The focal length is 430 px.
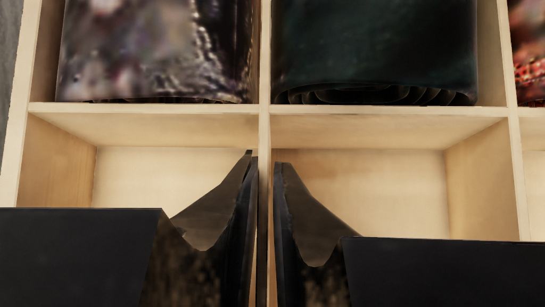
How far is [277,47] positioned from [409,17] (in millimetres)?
42

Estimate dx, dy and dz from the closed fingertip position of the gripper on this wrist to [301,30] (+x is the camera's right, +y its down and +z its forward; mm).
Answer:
(11, -37, -8)

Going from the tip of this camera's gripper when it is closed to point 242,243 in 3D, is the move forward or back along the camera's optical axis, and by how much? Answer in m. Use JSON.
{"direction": "back", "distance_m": 0.049}

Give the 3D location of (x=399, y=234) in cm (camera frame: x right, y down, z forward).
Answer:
(5.1, 3.2, 17.3)

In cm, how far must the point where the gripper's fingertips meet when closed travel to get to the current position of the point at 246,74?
2.6

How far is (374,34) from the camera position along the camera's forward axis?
125mm

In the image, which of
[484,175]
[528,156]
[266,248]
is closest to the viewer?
[266,248]

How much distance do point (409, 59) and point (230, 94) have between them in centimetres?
5.4

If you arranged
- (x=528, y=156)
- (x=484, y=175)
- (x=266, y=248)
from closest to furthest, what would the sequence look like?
(x=266, y=248), (x=484, y=175), (x=528, y=156)

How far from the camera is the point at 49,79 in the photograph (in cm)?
14.3

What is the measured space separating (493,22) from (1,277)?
0.491 feet

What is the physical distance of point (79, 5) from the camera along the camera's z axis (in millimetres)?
136

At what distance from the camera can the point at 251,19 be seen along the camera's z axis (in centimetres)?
15.1

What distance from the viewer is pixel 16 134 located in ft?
0.42

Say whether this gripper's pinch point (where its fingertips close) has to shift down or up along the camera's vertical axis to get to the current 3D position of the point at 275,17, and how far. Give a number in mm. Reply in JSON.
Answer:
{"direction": "up", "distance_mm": 45}

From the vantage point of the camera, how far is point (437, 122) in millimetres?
138

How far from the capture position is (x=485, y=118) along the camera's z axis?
0.434ft

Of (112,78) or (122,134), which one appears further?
(122,134)

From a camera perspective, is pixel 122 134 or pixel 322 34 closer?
pixel 322 34

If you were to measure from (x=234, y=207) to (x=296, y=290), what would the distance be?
23mm

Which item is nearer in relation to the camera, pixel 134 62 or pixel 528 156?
pixel 134 62

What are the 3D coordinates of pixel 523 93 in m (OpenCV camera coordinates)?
(0.077, -0.018, 0.134)

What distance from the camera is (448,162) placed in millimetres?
174

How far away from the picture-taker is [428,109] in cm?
13.0

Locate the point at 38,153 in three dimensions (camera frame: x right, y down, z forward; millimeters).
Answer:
(-74, 0, 137)

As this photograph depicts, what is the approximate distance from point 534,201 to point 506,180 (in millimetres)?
58

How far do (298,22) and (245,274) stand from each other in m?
0.08
